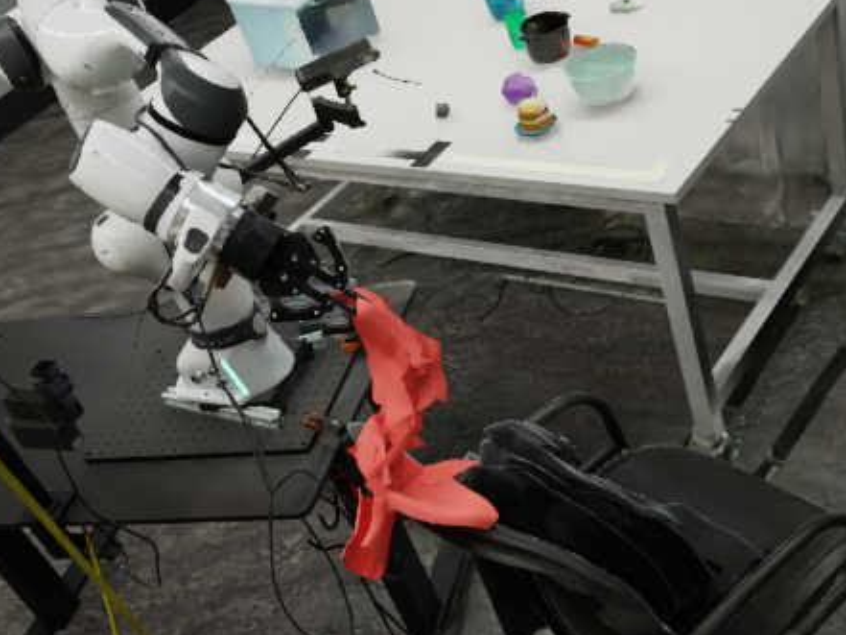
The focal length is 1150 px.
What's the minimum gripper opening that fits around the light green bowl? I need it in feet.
0.5
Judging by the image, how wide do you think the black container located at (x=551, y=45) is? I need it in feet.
0.4
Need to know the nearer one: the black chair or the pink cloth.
pink cloth
